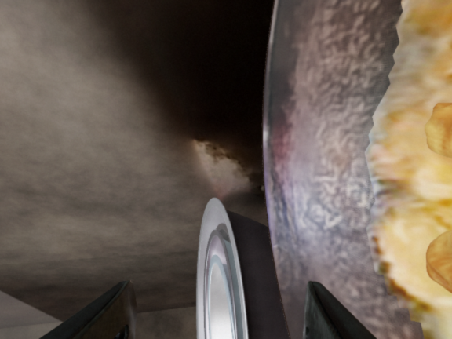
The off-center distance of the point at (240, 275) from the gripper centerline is 0.8 cm right.
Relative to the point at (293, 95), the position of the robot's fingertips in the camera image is lower.
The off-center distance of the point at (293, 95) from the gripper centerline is 7.4 cm right.
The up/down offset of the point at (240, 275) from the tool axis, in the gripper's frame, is 24.9 cm down.
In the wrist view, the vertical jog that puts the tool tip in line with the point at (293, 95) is 2.2 cm up.
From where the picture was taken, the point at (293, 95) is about 35.4 cm away.
